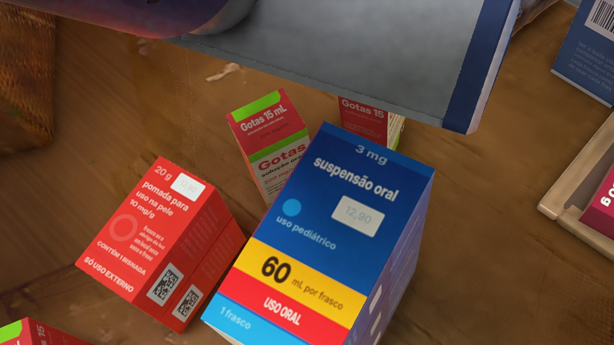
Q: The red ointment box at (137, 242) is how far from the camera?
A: approximately 0.328 m
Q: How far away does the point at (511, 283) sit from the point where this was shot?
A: approximately 0.385 m
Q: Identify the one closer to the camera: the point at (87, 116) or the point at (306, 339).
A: the point at (306, 339)
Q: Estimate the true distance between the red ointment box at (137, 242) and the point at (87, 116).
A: approximately 0.192 m
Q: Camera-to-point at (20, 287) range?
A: approximately 0.420 m
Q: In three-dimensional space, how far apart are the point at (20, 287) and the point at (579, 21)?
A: approximately 0.424 m
